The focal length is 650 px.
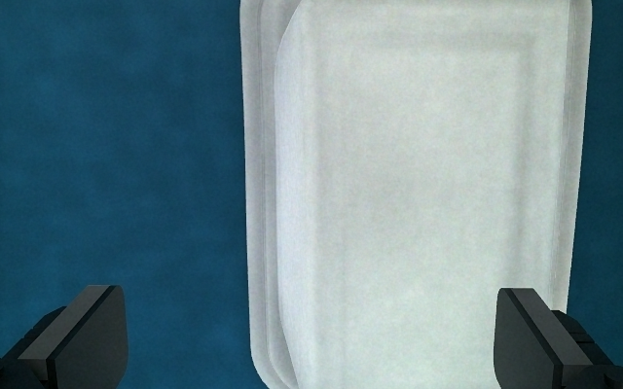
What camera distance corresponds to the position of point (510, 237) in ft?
0.659

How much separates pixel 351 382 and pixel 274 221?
66 mm

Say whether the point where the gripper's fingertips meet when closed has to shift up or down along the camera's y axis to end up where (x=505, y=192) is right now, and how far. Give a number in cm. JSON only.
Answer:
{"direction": "up", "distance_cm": 2.9}

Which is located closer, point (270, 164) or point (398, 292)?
point (398, 292)

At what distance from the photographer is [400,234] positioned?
0.201 meters

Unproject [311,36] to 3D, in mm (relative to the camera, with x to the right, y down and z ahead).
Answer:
(0, -46, 187)

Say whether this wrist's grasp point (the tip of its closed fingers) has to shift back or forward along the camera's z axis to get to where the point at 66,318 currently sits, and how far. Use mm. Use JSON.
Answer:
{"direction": "back", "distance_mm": 27}

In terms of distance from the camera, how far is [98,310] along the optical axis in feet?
0.435

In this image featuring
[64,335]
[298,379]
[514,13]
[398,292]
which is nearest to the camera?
[64,335]

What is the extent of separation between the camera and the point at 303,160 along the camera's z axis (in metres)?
0.200

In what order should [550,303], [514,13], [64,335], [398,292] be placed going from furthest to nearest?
[550,303], [398,292], [514,13], [64,335]

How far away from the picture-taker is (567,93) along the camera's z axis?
0.232 m

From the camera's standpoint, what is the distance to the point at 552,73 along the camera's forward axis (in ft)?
0.617

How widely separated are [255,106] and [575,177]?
0.124 m

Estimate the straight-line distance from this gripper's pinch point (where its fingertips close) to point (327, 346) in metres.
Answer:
0.058

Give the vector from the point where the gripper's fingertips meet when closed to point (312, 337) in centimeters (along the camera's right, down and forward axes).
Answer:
(0.1, 1.8, 5.5)

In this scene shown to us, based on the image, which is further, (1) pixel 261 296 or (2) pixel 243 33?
(1) pixel 261 296

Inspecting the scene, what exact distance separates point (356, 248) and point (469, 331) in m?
0.046

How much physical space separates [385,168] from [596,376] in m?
0.103

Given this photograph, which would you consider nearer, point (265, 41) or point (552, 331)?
point (552, 331)

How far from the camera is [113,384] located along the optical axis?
14.2 centimetres

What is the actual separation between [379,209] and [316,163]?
2.4 cm

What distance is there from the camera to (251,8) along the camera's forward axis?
231 mm

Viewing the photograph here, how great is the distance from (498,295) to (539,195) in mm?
63

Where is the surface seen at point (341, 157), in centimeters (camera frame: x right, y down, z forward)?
(0.9, -1.1, 19.5)

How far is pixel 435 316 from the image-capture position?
207 mm

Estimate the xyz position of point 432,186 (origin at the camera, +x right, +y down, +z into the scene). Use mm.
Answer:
(37, -3, 197)
